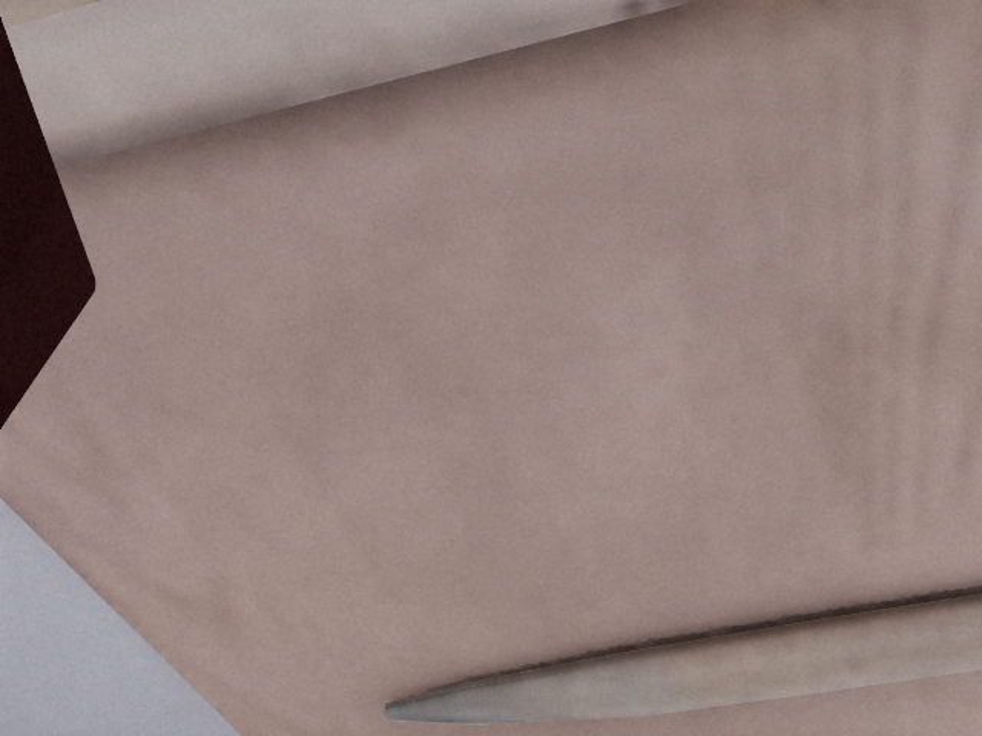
The surface at column 476, row 95 lies ahead of the gripper tips, along the gripper axis, by 8.8 cm.
Measured sideways from the fingers, the position of the surface at column 686, row 368 is 2.1 cm to the right.
In the left-right direction, the surface at column 476, row 95 is displaced from the claw by 1.6 cm to the left.
The gap from the gripper tips to the surface at column 705, row 428 is around 14.6 cm.
Measured along the approach axis, the fingertips are short of the surface at column 686, row 368 by 9.2 cm.
